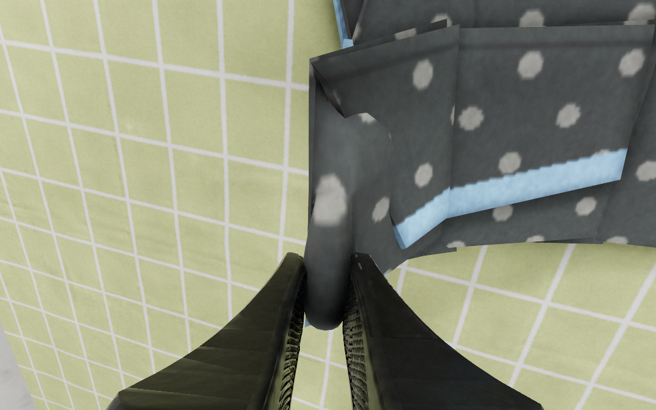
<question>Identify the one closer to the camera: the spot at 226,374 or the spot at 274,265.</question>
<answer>The spot at 226,374.</answer>
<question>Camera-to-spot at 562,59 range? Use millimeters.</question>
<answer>137 mm.</answer>
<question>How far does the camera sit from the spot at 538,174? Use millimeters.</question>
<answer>157 mm.</answer>
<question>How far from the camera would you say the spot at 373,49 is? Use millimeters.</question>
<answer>115 mm.</answer>
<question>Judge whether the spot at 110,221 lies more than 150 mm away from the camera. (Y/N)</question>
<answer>Y.</answer>
